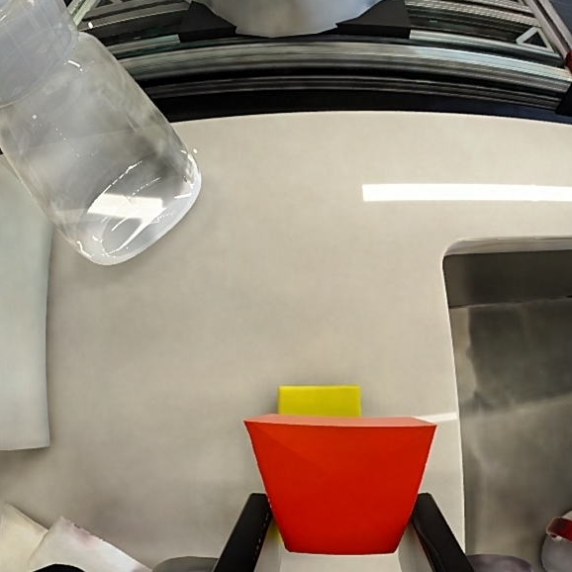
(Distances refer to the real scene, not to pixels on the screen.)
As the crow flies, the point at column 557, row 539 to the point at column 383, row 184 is 35.4 cm.
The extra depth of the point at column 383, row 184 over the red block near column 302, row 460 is 11.1 cm.
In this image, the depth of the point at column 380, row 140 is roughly 19.7 cm.
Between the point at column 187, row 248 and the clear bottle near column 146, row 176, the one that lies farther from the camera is the point at column 187, row 248.
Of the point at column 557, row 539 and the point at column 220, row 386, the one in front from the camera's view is the point at column 220, row 386.
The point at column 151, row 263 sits 18.7 cm from the camera.
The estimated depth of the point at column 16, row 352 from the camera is 15.3 cm.
